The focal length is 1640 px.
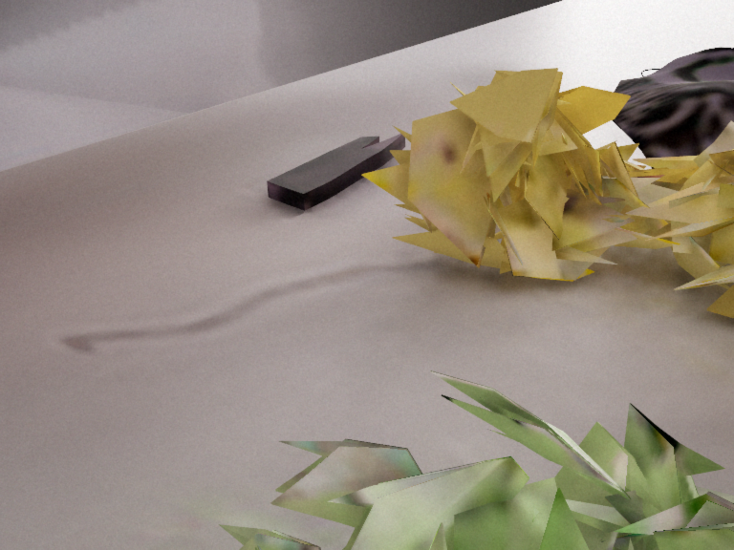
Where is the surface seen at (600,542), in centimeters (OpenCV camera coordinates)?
(5.2, 6.0, 36.8)

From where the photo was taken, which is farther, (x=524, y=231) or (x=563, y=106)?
(x=563, y=106)

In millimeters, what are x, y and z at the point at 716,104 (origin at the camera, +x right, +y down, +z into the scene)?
(146, -71, 686)

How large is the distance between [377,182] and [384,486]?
0.791 feet

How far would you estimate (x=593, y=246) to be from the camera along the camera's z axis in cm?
55.4

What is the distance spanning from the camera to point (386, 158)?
2.343ft

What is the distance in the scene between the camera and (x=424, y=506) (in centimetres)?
33.9

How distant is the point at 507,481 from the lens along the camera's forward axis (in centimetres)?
33.7

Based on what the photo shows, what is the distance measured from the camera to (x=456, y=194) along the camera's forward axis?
55.2 centimetres

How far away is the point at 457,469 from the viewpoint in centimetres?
33.6

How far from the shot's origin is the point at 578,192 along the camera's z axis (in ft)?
1.929

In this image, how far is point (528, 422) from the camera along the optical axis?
36.5 centimetres

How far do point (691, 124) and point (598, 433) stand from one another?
0.316 metres

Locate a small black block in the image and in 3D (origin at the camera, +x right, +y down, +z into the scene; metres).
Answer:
(323, 185), at (-0.018, -0.036, 0.667)

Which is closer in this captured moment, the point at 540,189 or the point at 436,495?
the point at 436,495

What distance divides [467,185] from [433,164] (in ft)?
0.047

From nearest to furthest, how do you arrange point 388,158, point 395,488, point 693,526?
1. point 693,526
2. point 395,488
3. point 388,158
